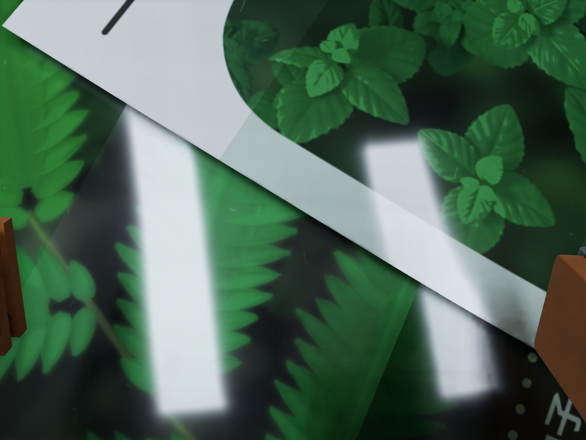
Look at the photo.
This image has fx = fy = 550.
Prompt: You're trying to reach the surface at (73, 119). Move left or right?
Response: left

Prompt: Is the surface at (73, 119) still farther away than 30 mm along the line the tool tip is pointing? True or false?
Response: true

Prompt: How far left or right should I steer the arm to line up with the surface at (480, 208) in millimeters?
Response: right by 39

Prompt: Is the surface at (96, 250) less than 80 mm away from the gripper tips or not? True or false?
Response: true

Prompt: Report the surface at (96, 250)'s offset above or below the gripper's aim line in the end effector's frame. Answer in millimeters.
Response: down by 11

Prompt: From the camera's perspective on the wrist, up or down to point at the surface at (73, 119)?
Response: up

